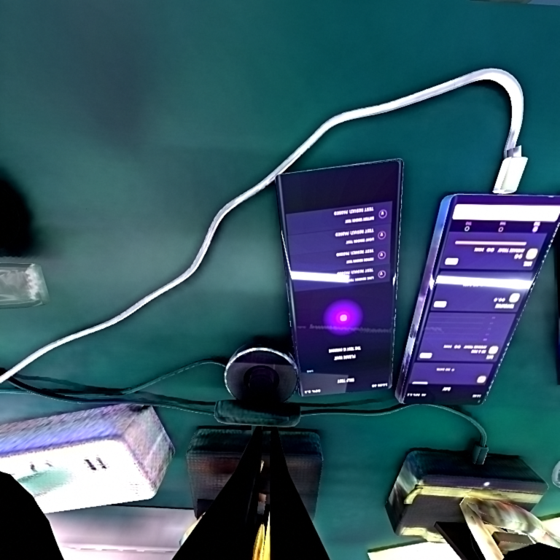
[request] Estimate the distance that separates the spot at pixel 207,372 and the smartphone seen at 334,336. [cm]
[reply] 10.8 cm
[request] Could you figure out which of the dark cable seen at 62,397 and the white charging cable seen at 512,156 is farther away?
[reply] The dark cable
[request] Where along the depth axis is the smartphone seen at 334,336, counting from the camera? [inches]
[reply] 5.2 in
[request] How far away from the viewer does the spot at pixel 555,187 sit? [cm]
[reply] 11.3 cm
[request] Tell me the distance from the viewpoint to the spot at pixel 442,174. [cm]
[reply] 11.2 cm
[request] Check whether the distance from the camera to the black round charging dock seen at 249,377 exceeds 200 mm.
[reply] No
